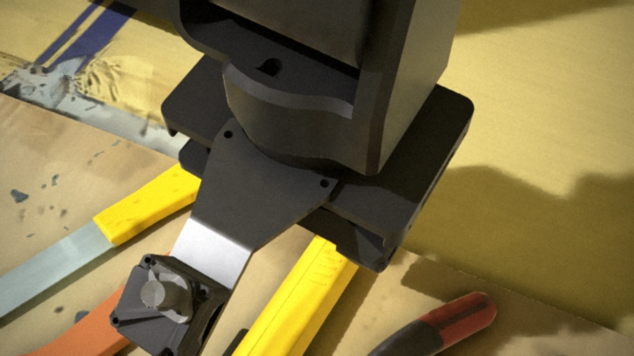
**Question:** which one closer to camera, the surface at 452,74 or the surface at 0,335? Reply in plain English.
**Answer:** The surface at 0,335 is closest.

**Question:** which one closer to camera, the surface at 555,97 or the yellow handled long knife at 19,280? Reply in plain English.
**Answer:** The yellow handled long knife at 19,280 is closest.

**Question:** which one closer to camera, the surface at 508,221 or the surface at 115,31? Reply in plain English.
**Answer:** The surface at 508,221 is closest.

